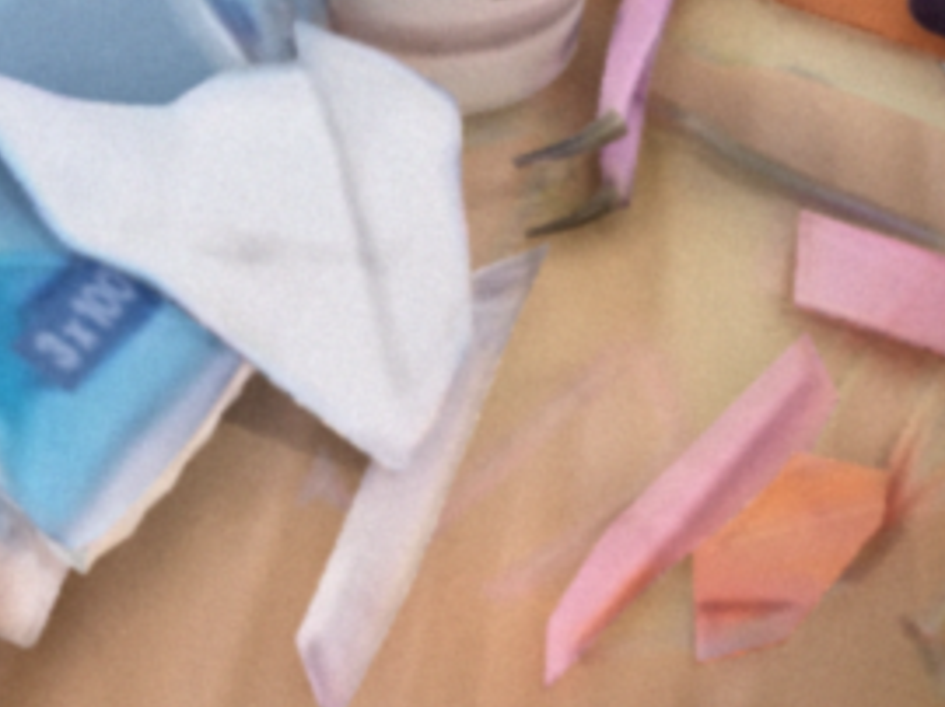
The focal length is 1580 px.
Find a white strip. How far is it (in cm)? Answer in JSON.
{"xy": [411, 509], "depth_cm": 23.9}
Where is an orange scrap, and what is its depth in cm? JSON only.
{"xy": [789, 579], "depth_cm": 22.5}
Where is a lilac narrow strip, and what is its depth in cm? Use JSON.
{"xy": [635, 29], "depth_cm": 30.7}
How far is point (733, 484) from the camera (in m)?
0.238
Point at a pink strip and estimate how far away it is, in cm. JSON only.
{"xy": [771, 407], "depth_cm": 24.9}
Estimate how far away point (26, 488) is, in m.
0.208
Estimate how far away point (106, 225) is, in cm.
24.1
